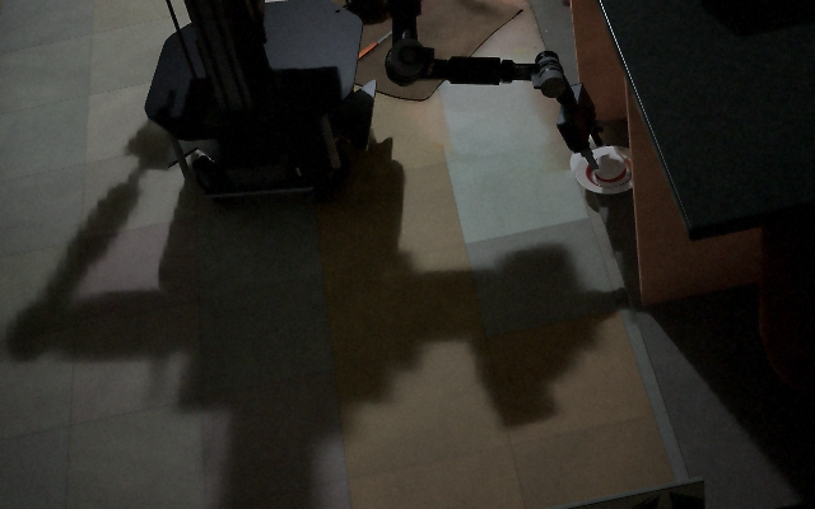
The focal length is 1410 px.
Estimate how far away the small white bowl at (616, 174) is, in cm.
345.7
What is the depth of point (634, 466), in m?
2.86
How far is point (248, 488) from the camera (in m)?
2.99
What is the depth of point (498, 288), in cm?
326.9
